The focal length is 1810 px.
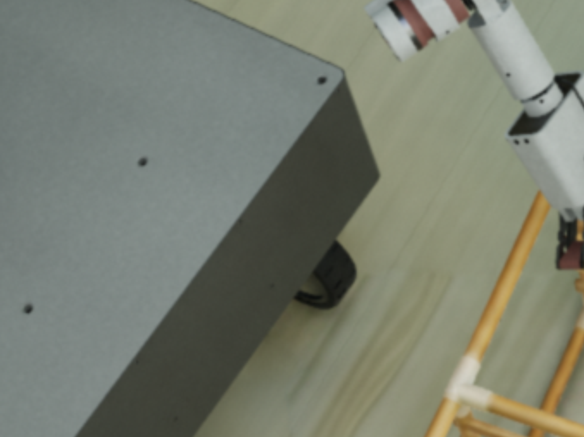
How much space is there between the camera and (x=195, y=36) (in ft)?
6.154

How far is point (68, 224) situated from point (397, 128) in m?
0.573

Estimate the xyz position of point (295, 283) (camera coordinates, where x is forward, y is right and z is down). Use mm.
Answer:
(1905, 4, 68)

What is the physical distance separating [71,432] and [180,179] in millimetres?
279

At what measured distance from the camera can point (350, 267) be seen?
2.032 meters

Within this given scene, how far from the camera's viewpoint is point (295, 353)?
6.902 ft

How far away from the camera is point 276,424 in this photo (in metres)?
2.063

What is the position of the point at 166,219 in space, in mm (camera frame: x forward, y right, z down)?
(1769, -122, 1)

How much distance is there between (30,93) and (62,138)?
73mm

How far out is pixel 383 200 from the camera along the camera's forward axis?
218.2 centimetres

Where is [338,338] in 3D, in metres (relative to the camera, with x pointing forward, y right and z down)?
(2.101, 0.054, 0.139)

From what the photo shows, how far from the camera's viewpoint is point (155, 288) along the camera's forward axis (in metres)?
1.732

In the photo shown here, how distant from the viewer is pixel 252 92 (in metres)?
1.824

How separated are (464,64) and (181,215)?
2.020 feet

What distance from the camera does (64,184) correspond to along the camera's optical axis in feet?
5.965

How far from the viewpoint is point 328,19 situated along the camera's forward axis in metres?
2.340

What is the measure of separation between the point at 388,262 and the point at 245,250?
1.267 feet
